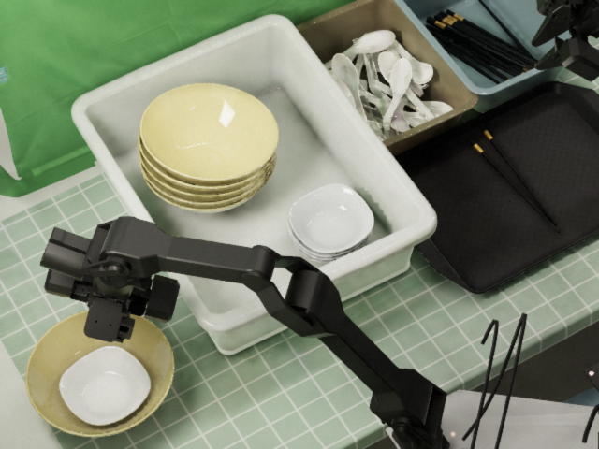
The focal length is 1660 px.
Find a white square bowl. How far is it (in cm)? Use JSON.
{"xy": [108, 399], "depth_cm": 248.9}
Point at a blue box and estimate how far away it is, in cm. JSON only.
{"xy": [487, 86], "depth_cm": 284.2}
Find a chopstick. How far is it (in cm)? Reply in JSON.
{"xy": [474, 41], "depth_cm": 288.1}
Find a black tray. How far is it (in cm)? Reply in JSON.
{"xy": [549, 160], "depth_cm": 274.2}
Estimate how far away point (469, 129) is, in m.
2.785
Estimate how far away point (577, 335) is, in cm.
342.4
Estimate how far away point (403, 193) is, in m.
2.546
